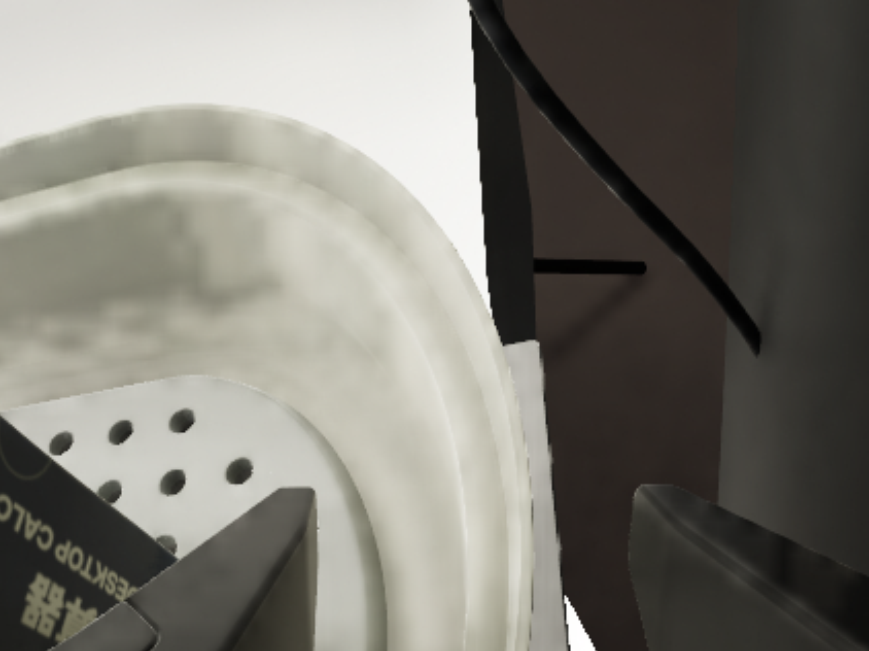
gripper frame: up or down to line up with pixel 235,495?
down
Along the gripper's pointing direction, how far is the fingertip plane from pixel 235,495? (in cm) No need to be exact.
9 centimeters
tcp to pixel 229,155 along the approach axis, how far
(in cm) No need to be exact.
11 centimeters
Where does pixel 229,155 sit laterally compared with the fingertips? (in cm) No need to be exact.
4 centimeters to the left
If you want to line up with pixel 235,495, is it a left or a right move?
left
